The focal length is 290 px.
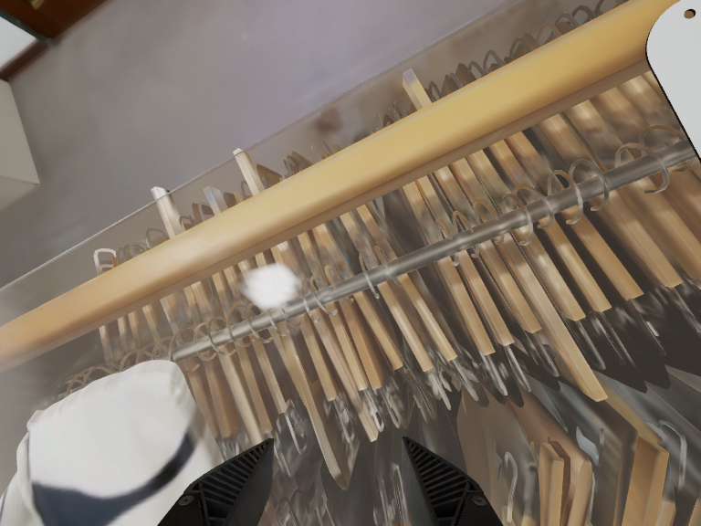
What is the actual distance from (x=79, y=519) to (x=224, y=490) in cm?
16.9

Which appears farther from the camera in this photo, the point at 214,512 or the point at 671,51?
the point at 671,51

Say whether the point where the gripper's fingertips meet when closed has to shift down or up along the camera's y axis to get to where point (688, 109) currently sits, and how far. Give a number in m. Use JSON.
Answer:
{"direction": "up", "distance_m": 0.190}

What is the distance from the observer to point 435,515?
0.104 metres

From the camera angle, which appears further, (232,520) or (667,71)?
(667,71)

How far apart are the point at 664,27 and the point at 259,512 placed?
0.321 meters

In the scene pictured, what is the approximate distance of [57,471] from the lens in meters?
0.205

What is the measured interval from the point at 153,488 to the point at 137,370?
0.082 meters

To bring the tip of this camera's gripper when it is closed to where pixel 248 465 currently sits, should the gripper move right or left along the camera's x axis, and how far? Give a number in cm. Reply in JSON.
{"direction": "left", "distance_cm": 4.1}

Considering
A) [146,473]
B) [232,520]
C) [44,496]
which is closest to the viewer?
[232,520]

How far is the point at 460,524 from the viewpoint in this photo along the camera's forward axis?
100 mm

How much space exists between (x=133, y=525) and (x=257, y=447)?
0.118 meters

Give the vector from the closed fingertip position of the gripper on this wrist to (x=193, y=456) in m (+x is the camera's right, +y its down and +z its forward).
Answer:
(-0.098, 0.021, 0.029)

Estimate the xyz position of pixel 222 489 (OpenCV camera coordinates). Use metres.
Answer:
(-0.052, 0.092, 0.117)

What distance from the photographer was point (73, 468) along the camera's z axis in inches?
7.87

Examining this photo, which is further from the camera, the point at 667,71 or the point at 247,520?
the point at 667,71

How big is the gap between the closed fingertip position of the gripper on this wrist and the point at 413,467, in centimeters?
5.2

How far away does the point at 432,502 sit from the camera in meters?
0.110

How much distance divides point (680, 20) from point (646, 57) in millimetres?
22

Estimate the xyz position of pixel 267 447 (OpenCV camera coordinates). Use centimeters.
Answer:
(-4.3, 9.5, 14.9)

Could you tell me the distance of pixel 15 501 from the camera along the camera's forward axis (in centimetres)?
22.7

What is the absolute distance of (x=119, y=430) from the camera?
197mm

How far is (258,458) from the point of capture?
140 millimetres

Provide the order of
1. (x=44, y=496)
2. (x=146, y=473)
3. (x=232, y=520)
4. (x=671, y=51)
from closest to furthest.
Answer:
(x=232, y=520) → (x=671, y=51) → (x=146, y=473) → (x=44, y=496)

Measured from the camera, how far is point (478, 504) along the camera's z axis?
0.108 m

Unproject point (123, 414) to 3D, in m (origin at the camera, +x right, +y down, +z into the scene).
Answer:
(-0.158, 0.105, 0.201)

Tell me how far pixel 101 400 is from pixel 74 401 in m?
0.037
